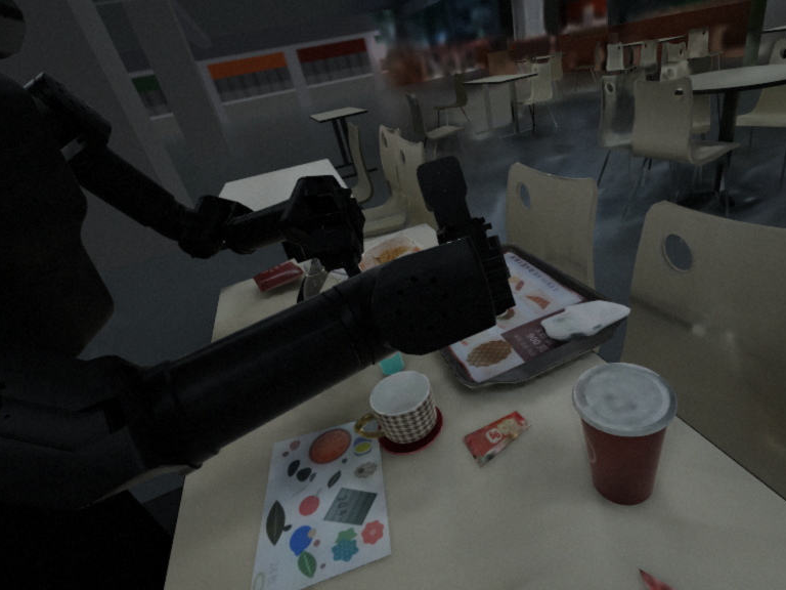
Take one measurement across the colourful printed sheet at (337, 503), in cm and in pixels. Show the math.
Actual size ≈ 15.0 cm
Edge pixels: (263, 512), (385, 498)
Size in the image = √((385 − 263)² + (512 − 498)²) = 123 px
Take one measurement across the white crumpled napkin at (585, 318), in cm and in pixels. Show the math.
Actual size ≈ 13.1 cm
Edge pixels: (545, 330), (627, 307)
Size in the image = √((627 − 545)² + (330 − 307)²) = 85 px
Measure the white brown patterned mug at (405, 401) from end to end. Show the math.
Actual size ≈ 9.1 cm
Edge pixels: (387, 437), (421, 372)
Size in the image = √((421 − 387)² + (437 − 372)²) = 73 px
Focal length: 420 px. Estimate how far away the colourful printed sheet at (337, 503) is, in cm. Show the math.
Depth = focal length × actual size / size in the image = 420 × 15.0 / 123 = 51.2 cm
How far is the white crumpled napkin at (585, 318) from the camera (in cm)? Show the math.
Depth = focal length × actual size / size in the image = 420 × 13.1 / 85 = 64.7 cm
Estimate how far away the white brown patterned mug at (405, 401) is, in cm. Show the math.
Depth = focal length × actual size / size in the image = 420 × 9.1 / 73 = 52.4 cm
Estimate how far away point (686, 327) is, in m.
0.80
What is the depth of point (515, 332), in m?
0.70
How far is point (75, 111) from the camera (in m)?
0.67
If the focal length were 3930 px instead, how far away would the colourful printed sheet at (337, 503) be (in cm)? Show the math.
Depth = focal length × actual size / size in the image = 3930 × 15.0 / 123 = 479.3 cm
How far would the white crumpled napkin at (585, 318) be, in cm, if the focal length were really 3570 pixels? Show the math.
Depth = focal length × actual size / size in the image = 3570 × 13.1 / 85 = 550.2 cm
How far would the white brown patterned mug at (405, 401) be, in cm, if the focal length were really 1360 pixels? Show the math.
Depth = focal length × actual size / size in the image = 1360 × 9.1 / 73 = 169.5 cm
